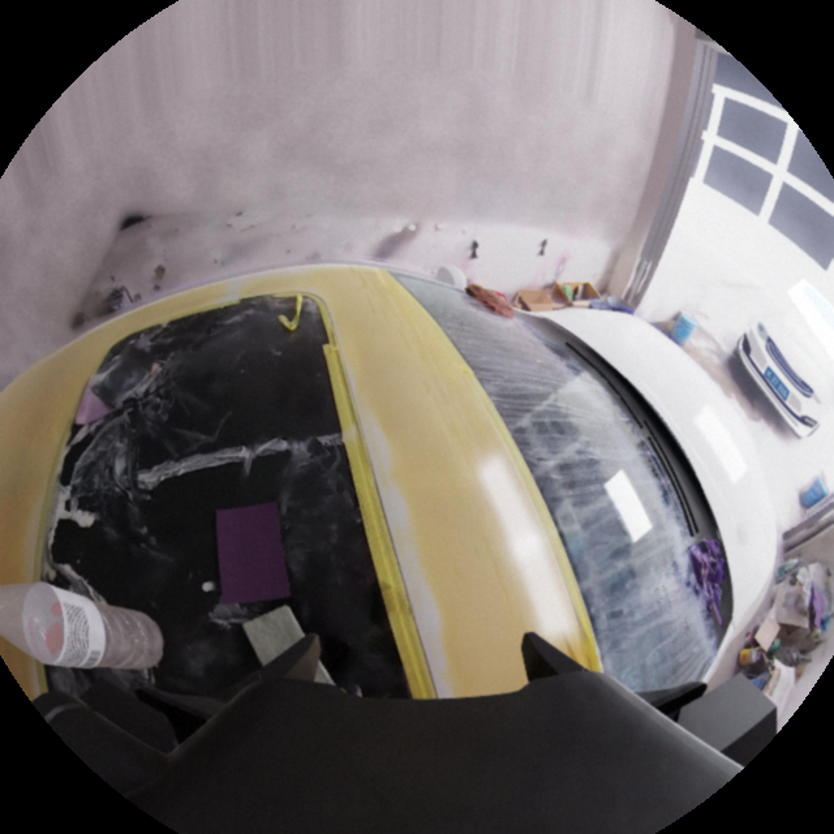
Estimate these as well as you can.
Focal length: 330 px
The approach-axis offset between the TCP and the clear plastic bottle at x=140, y=647 is 1.9 in.
Aligning the claw with the clear plastic bottle at x=140, y=647 in the tool frame takes 10.0 in to the left and 4.6 in down.
Relative to the gripper's fingertips, the spot at pixel x=265, y=644 is positioned 5.6 in to the left, 4.9 in down and 4.3 in forward.
Depth-wise, along the approach, the purple sandpaper sheet at x=256, y=579 lies in front of the fingers by 6.3 in.
Before approaching the spot at pixel x=262, y=648, the arm must first move 5.7 in to the left and 5.0 in down.
Horizontally, the purple sandpaper sheet at x=256, y=579 is offset from the gripper to the left.
